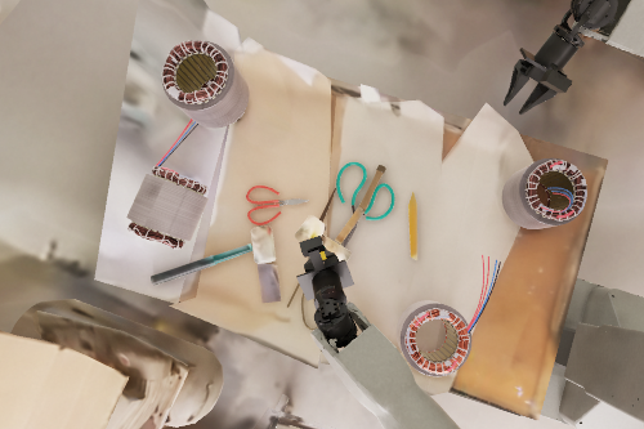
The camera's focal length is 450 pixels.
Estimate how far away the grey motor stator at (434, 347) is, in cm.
87.0
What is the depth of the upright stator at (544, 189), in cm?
96.5
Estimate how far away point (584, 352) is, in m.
1.22
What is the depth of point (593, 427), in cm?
145.8
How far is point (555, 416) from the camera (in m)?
1.58
